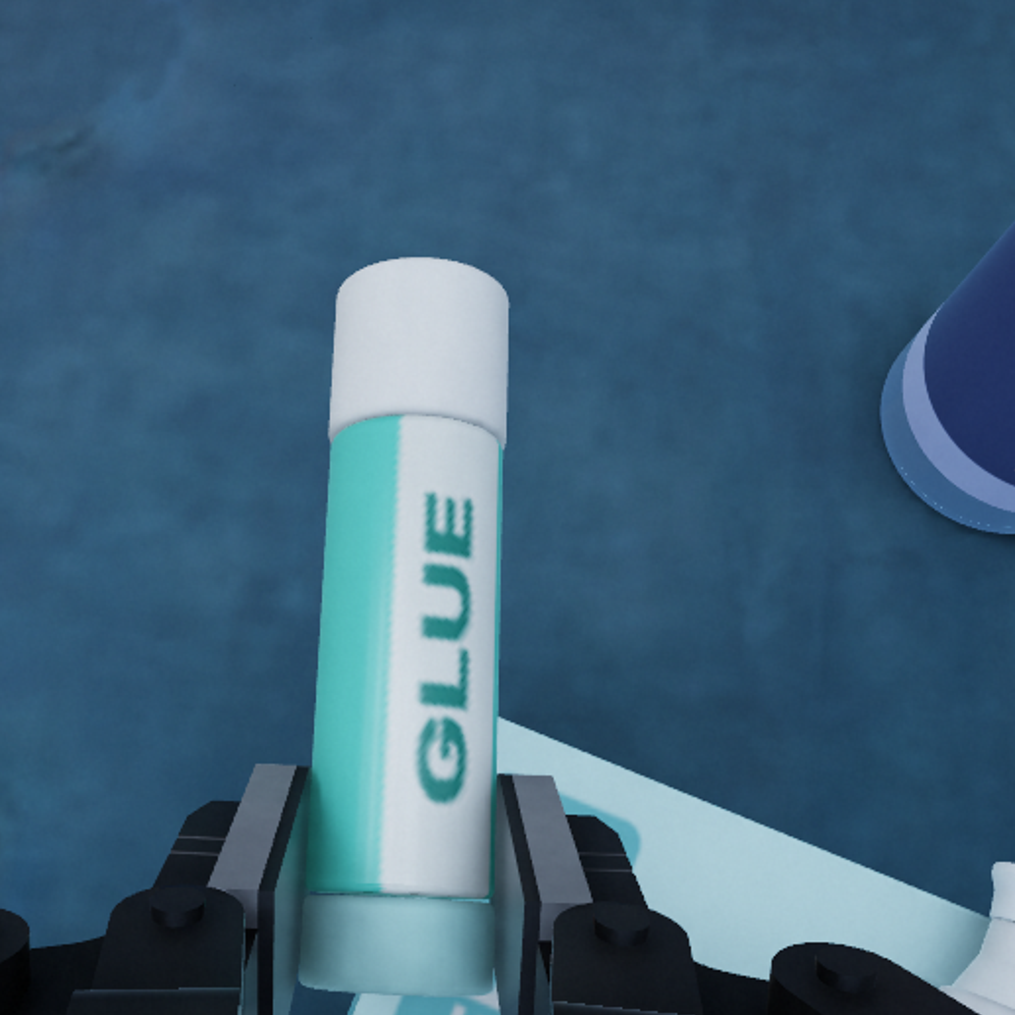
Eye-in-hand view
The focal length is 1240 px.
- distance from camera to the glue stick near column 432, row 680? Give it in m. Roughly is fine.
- approximately 0.15 m
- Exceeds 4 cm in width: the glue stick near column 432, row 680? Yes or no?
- no
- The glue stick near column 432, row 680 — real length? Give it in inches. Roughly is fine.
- approximately 3 in
